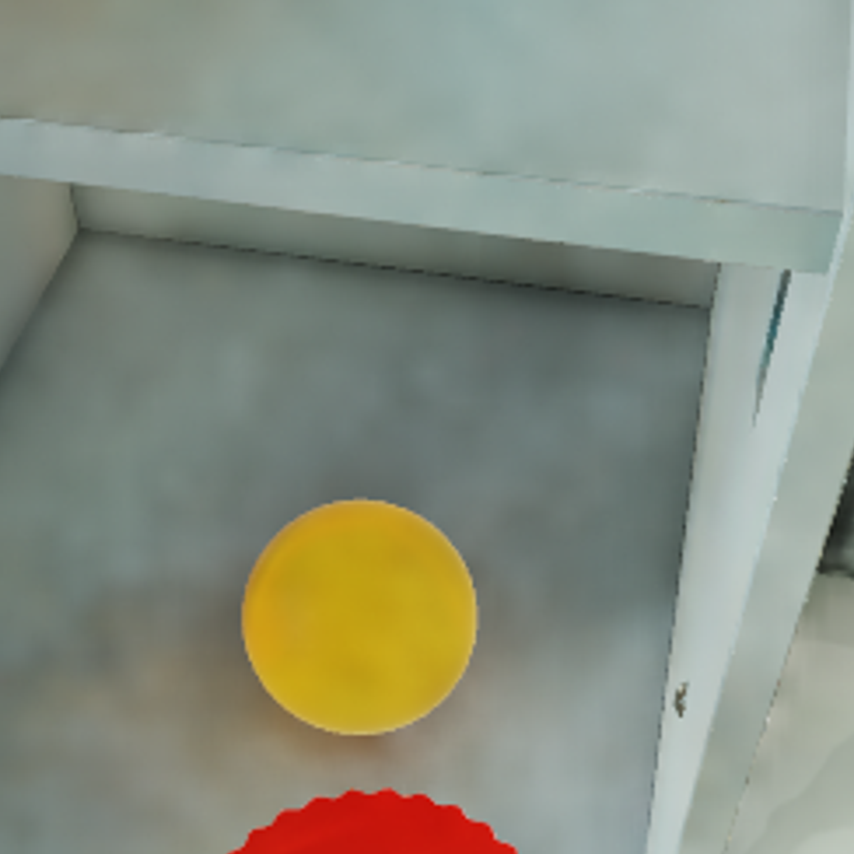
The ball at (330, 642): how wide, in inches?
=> 2.4 in
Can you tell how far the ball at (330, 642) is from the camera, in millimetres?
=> 367 mm
